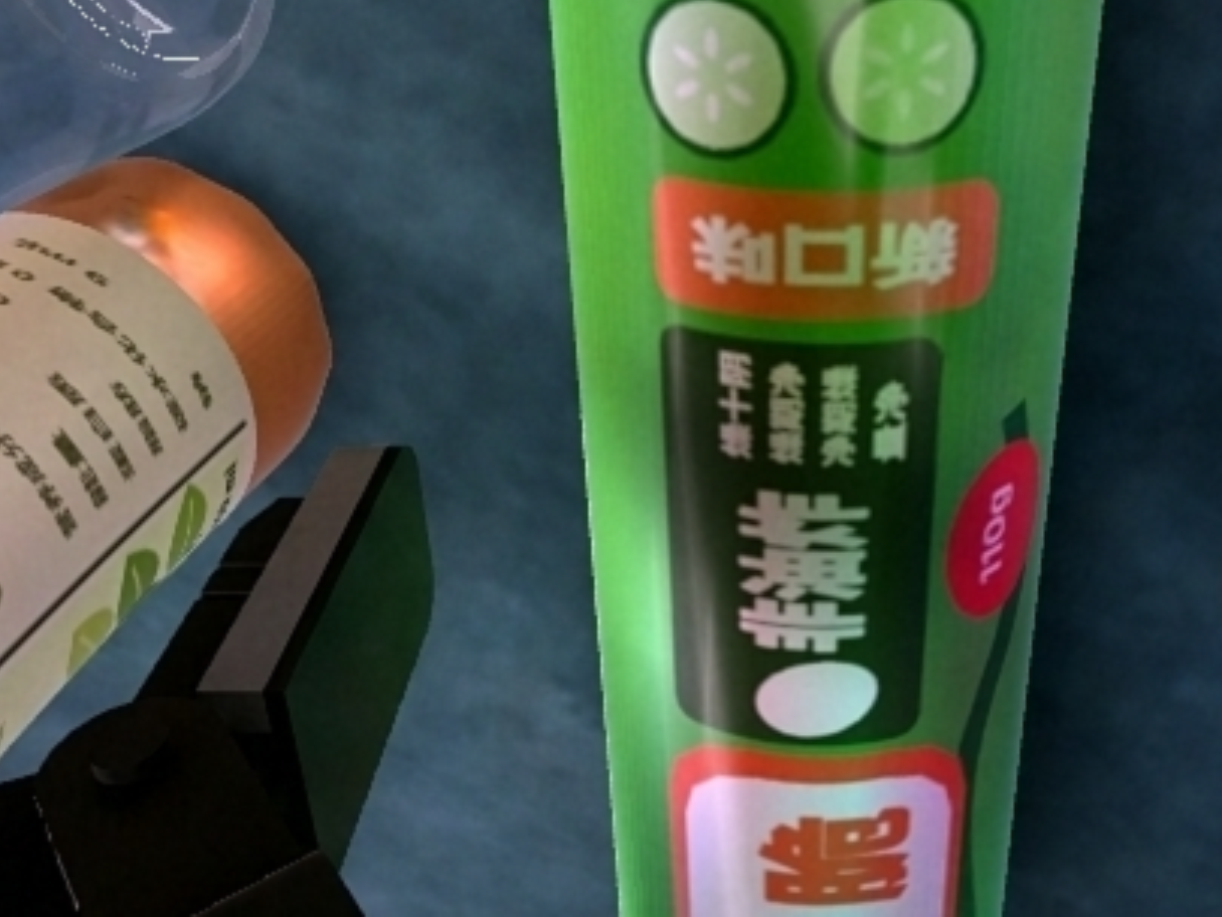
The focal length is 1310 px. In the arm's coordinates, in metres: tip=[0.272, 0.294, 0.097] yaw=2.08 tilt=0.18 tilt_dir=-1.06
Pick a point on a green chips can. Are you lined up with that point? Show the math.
Green chips can: at (743, 372)
Spot straight below the gripper: (844, 431)
Offset right in the image ~ -0.012 m
Offset up in the image ~ 0.008 m
Image right, in the arm's axes = (cos(yaw), sin(yaw)) = (cos(2.08), sin(2.08)) = (-0.487, 0.873)
Image up, in the arm's axes = (-sin(yaw), cos(yaw)) = (-0.873, -0.487)
Move = offset right * image right + offset up * image up = -0.012 * (-0.487, 0.873) + 0.008 * (-0.873, -0.487) = (-0.001, -0.014) m
New position = tip + move = (0.272, 0.294) + (-0.001, -0.014) = (0.271, 0.280) m
Distance to move = sqrt((-0.001)**2 + (-0.014)**2) = 0.014 m
Lined up (within 0.02 m)? 0.014 < 0.02, so yes
